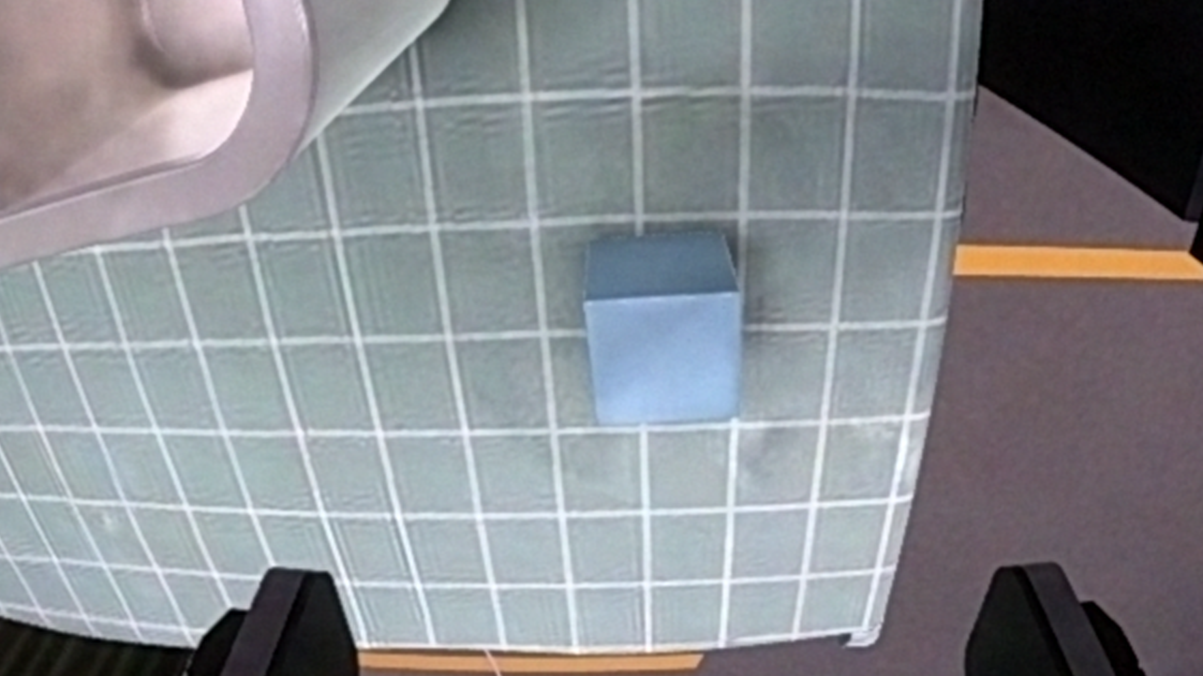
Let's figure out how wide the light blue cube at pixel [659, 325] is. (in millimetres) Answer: 51 millimetres
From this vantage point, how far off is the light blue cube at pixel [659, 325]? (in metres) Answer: 0.277 metres
